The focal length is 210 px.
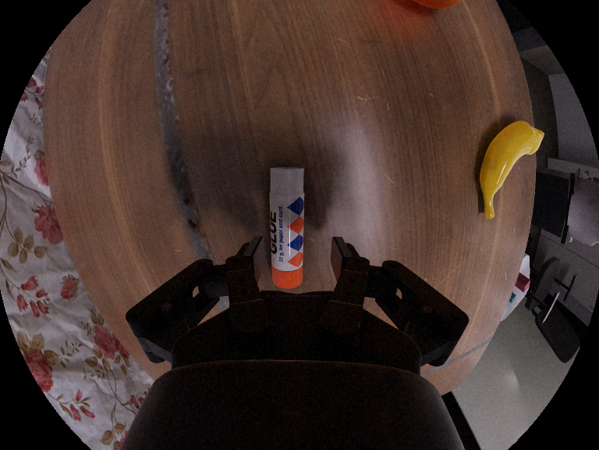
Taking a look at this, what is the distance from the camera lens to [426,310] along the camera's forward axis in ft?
0.220

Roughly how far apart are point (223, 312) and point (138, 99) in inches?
8.36

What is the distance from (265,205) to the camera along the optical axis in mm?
176

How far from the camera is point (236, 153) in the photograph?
16.2 centimetres

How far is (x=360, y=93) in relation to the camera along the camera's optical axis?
0.485 feet

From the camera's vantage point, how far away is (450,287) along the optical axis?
21.5 cm

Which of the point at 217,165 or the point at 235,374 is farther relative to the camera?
the point at 217,165

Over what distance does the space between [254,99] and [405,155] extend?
0.451ft

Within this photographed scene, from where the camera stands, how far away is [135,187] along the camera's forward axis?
165 mm

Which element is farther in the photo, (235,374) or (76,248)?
(76,248)

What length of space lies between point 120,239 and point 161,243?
0.064m

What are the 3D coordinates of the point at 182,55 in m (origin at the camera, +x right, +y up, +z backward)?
(-0.107, 0.155, -0.128)

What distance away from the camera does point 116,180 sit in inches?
6.36

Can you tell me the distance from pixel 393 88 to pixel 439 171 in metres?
0.089

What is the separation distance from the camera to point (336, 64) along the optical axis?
139 millimetres

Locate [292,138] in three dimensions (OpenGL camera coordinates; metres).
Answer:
(-0.006, 0.069, -0.160)
